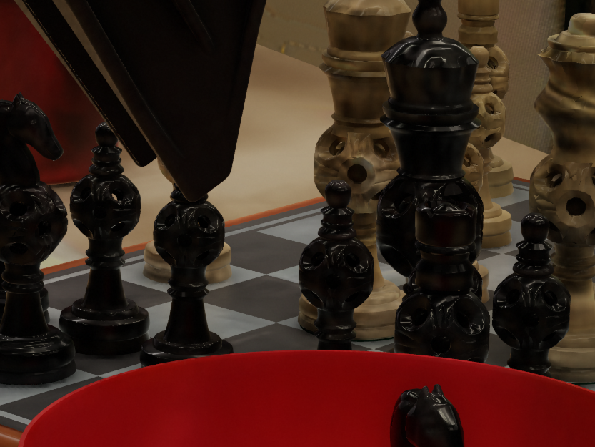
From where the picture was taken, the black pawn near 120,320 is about 809 mm away.
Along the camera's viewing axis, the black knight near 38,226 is 786 mm out.
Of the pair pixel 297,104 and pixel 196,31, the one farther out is pixel 297,104.
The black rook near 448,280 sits 666 mm from the camera.
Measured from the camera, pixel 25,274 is 778 mm away.
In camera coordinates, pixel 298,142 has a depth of 1192 mm.
